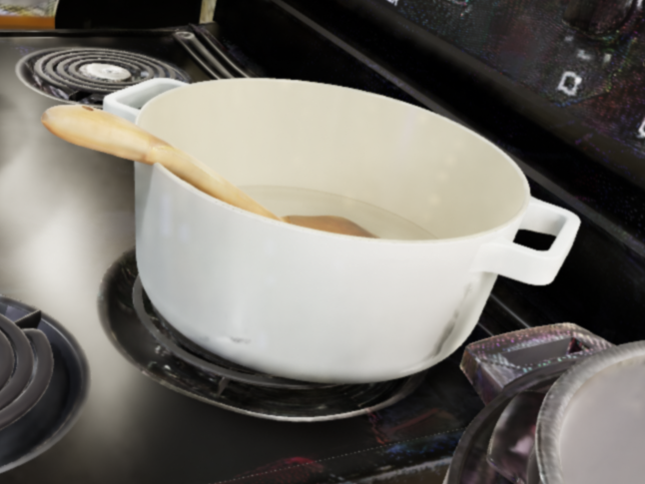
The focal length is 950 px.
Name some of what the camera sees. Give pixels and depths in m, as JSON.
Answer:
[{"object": "white pot", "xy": [390, 206], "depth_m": 0.716}, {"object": "burner knob", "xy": [589, 6], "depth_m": 0.596}]

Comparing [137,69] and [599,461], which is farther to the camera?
[137,69]

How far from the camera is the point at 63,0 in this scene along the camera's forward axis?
1.20 meters

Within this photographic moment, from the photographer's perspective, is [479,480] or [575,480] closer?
[479,480]

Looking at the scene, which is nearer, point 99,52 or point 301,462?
point 301,462

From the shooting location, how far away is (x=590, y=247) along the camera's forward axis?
0.66m

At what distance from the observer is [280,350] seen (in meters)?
0.53

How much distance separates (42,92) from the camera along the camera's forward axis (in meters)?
0.91

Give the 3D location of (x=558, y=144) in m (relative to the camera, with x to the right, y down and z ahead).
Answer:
(0.159, -0.066, 0.653)

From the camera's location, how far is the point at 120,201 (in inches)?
28.86

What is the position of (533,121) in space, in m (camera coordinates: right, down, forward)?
(0.142, -0.081, 0.654)

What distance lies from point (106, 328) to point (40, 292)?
56 mm

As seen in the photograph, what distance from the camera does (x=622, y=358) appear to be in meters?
0.35

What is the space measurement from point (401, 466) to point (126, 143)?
22.8 centimetres

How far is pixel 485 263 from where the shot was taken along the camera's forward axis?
532 millimetres

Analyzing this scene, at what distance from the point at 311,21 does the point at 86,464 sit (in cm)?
60.0

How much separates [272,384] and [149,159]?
0.484 ft

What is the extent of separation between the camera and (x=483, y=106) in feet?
2.39
